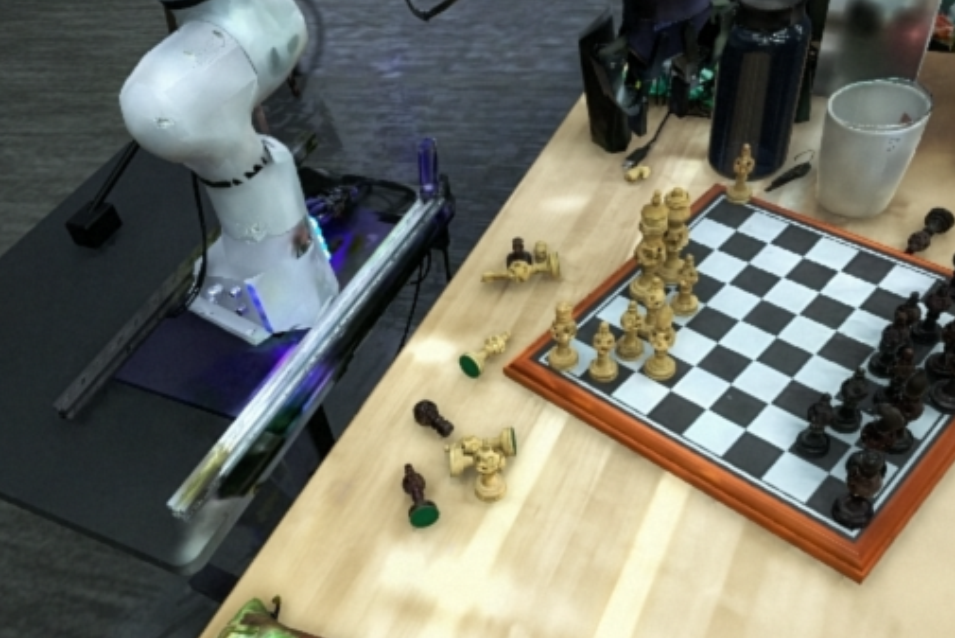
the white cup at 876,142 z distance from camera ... 35.3 inches.
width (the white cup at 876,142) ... 3.7 inches.
